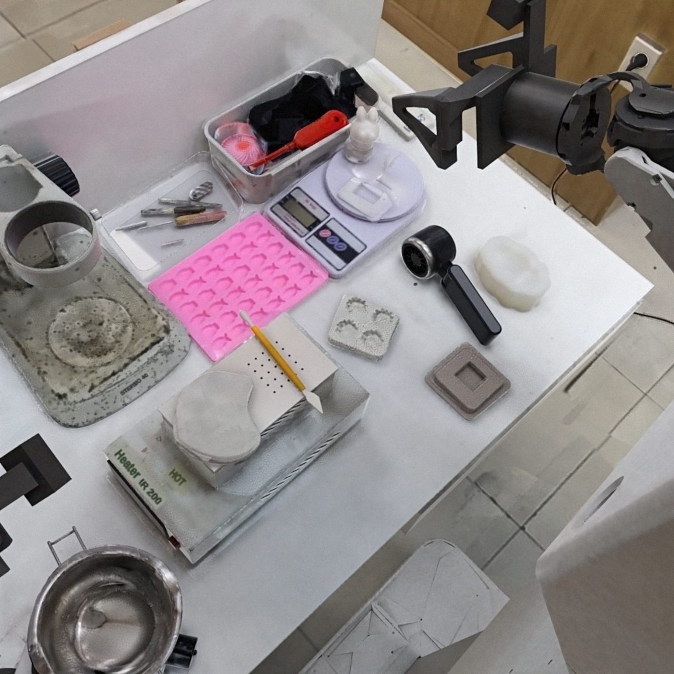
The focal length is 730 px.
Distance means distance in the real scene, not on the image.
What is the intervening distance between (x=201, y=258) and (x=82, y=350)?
195mm

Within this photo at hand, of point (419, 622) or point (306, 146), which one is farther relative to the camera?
point (419, 622)

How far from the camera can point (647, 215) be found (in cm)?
52.4

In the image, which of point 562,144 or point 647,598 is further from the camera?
point 562,144

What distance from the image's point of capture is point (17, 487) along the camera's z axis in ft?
1.681

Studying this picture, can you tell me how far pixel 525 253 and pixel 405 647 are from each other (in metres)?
0.717

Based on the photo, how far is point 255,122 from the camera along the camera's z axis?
1.031m

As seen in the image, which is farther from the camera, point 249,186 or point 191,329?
point 249,186

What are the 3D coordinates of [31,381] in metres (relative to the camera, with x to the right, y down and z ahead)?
(-0.358, 0.052, 0.854)

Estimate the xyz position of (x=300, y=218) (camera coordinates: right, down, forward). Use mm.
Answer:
(-50, -163, 1001)

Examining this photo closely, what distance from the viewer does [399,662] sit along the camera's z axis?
4.083ft

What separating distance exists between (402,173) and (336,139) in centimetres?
10.5

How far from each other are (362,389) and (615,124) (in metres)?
0.402

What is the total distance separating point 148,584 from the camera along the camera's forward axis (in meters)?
0.708

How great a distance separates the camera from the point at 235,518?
2.485 ft

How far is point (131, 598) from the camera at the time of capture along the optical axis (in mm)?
707

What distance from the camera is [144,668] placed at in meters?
0.675
